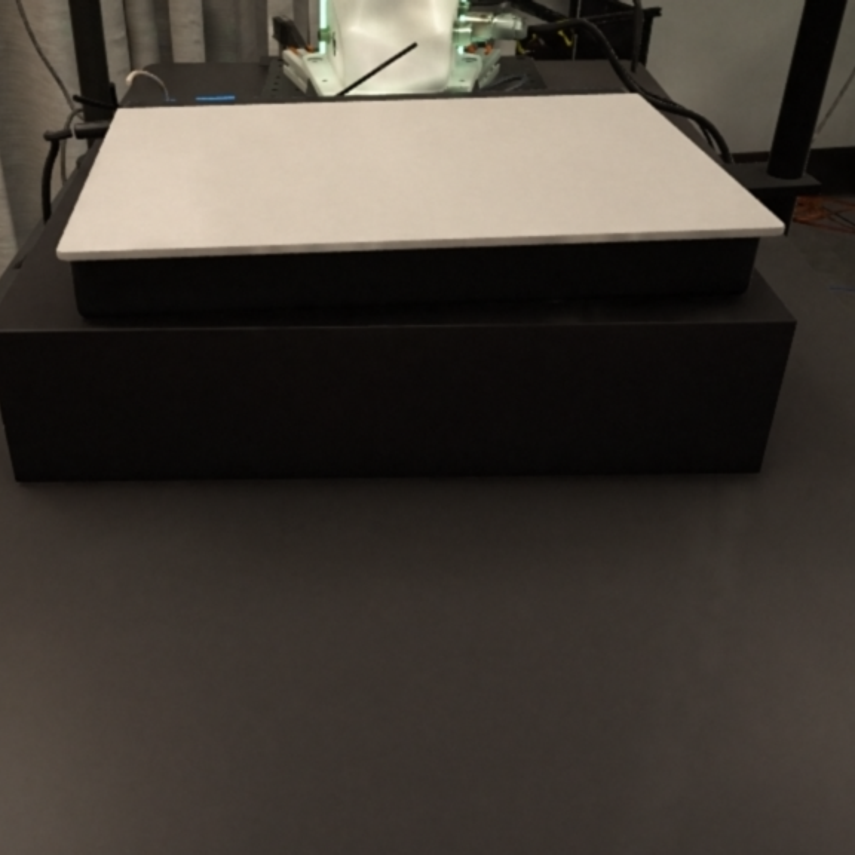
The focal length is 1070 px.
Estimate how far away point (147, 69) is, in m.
1.30
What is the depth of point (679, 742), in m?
0.42
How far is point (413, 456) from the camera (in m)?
0.56
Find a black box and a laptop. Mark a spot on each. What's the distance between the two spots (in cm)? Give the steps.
Black box: at (425, 407), depth: about 54.9 cm
Laptop: at (613, 233), depth: about 49.6 cm
Offset in the image plane: about 11.5 cm
Depth offset = 54.9 - 49.6 = 5.3 cm
Straight-line distance = sqrt(offset in the image plane^2 + depth offset^2) = sqrt(11.5^2 + 5.3^2) = 12.7 cm
